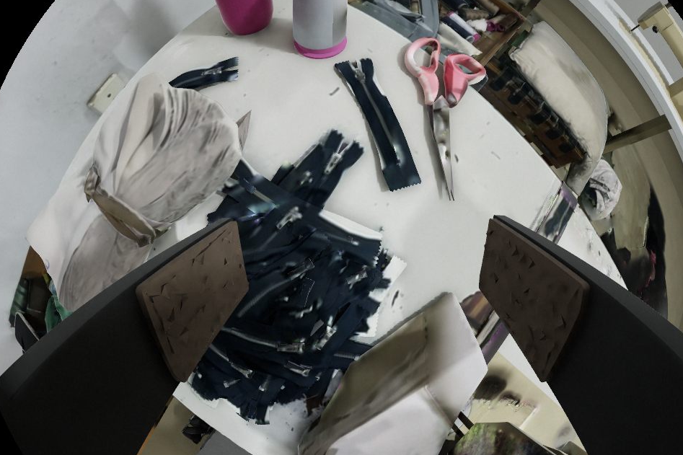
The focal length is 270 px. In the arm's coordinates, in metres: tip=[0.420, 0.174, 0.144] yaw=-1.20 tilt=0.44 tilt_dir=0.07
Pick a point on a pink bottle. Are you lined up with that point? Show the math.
Pink bottle: pixel (250, 4)
Where the gripper would land: (340, 259)
Offset right in the image ≈ -0.107 m
Offset up in the image ≈ 0.273 m
Image right, in the arm's axes = (cos(yaw), sin(yaw)) = (cos(-1.20), sin(-1.20)) = (0.362, -0.932)
Image up, in the arm's axes = (-sin(yaw), cos(yaw)) = (0.932, 0.362)
Move = offset right × image right + offset up × image up = -0.107 × (0.362, -0.932) + 0.273 × (0.932, 0.362) = (0.216, 0.199) m
New position = tip + move = (0.420, 0.174) + (0.216, 0.199) = (0.636, 0.373) m
Length of the move = √(0.216² + 0.199²) = 0.294 m
Lined up (within 0.02 m)? 0.294 ≥ 0.02, so no
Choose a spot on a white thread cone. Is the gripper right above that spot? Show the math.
White thread cone: pixel (316, 22)
Where the gripper would land: (340, 259)
Offset right in the image ≈ -0.030 m
Offset up in the image ≈ 0.226 m
Image right, in the arm's axes = (cos(yaw), sin(yaw)) = (cos(-1.20), sin(-1.20)) = (0.362, -0.932)
Image up, in the arm's axes = (-sin(yaw), cos(yaw)) = (0.932, 0.362)
Move = offset right × image right + offset up × image up = -0.030 × (0.362, -0.932) + 0.226 × (0.932, 0.362) = (0.200, 0.110) m
New position = tip + move = (0.420, 0.174) + (0.200, 0.110) = (0.620, 0.284) m
Length of the move = √(0.200² + 0.110²) = 0.228 m
Lined up (within 0.02 m)? 0.228 ≥ 0.02, so no
